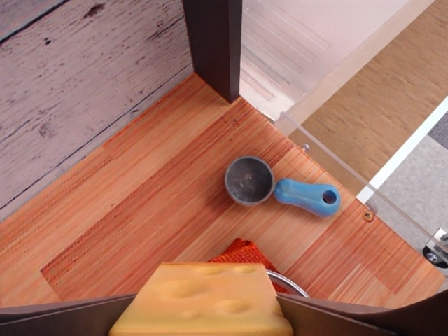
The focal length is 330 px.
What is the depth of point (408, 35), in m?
0.455
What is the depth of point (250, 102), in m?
0.283
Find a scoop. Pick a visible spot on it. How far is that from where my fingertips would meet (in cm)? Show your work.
Where the fingertips would meet: at (205, 305), depth ≈ 10.4 cm
Scoop: at (248, 178), depth ≈ 25.6 cm
Forward = object depth - fingertip depth = 25.6 - 10.4 = 15.2 cm
Right of the fingertips ≈ 2.4 cm
Down from the fingertips ≈ -3.4 cm
Distance = √(forward² + right² + down²) = √(15.2² + 2.4² + (-3.4)²) = 15.8 cm
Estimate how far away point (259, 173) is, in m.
0.254
